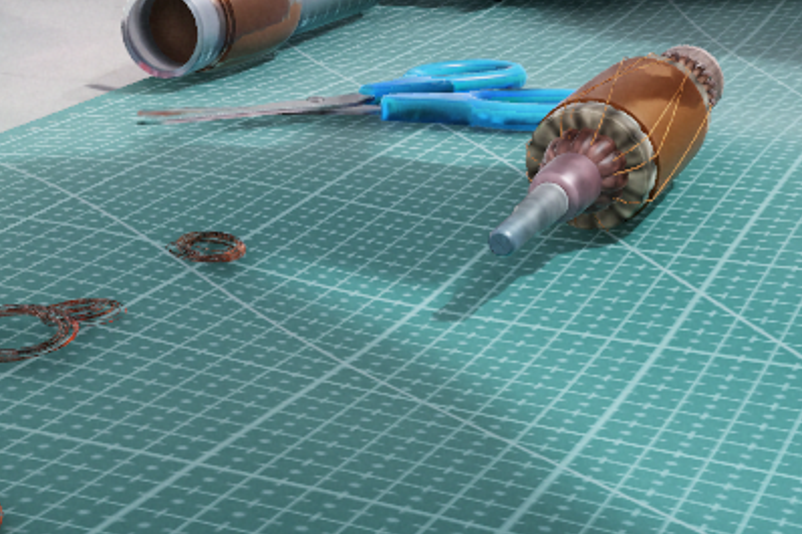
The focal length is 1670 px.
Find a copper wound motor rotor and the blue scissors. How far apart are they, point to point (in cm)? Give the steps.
Copper wound motor rotor: pixel (617, 111), depth ≈ 38.9 cm
Blue scissors: pixel (424, 99), depth ≈ 48.9 cm
Difference in the image plane ≈ 3.5 cm
Depth difference = 48.9 - 38.9 = 10.0 cm
Straight-line distance = √(difference in the image plane² + depth difference²) = √(3.5² + 10.0²) = 10.6 cm
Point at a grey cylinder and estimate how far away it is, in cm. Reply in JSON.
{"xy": [277, 5], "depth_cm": 57.5}
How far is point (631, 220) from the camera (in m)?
0.404
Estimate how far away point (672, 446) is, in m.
0.285
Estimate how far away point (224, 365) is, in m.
0.317
